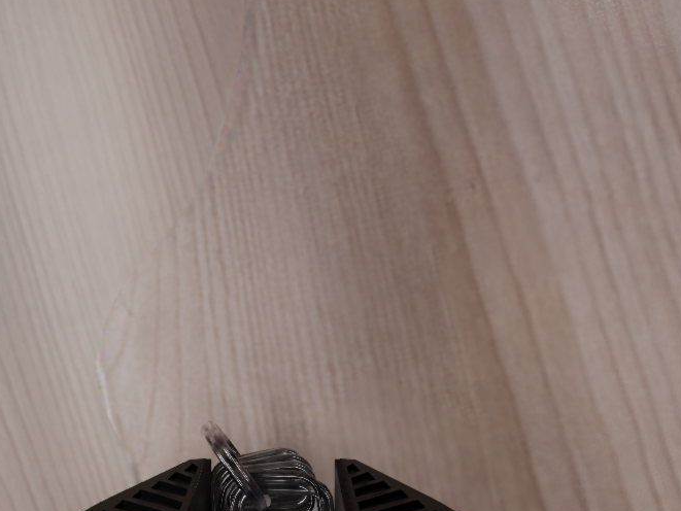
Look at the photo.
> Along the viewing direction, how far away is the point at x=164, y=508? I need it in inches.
Estimated at 4.7 inches.
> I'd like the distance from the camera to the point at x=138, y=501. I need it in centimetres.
12.2 centimetres from the camera.
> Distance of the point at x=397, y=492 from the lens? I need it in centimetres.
Looks like 13.0 centimetres.
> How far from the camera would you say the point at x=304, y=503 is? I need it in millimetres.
Around 141 millimetres.
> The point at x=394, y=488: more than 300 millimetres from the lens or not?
no
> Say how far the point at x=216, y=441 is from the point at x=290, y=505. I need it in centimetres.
Best guess: 2.2 centimetres.
